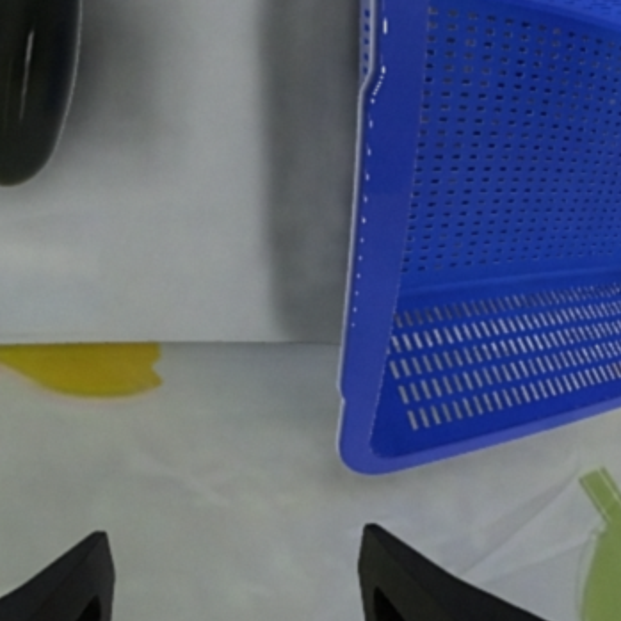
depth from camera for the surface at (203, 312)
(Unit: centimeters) 31.5 centimeters
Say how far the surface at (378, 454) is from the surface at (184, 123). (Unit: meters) 0.198 meters
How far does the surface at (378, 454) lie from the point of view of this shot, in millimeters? 272 millimeters
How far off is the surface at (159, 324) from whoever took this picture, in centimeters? 31.0 centimeters
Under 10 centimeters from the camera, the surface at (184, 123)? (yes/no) no
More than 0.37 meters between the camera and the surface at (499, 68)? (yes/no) no
